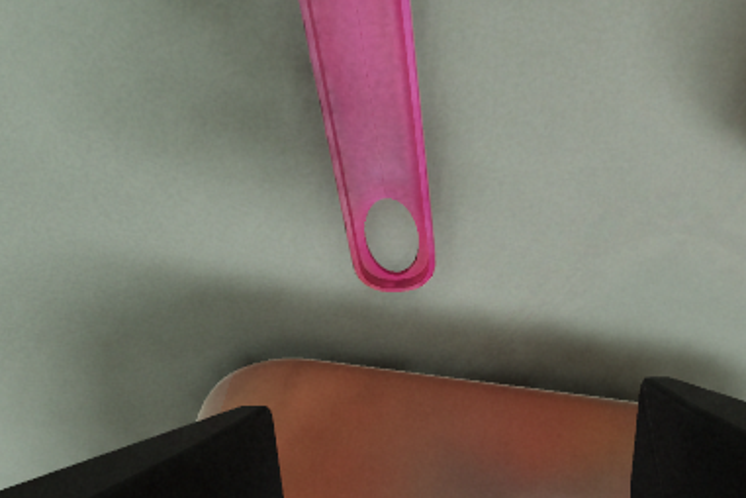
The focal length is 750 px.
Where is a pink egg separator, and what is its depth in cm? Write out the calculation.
Pixel: (353, 110)
Edges: (325, 132), (422, 123)
Span in pixels = sqrt((422 - 325)^2 + (132 - 123)^2) = 97 px
Physical span: about 2.3 cm
Distance = focal length * physical span / span in pixels = 750 * 2.3 / 97 = 17.8 cm
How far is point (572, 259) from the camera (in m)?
0.221
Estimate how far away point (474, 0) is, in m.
0.165
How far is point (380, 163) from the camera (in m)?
0.190
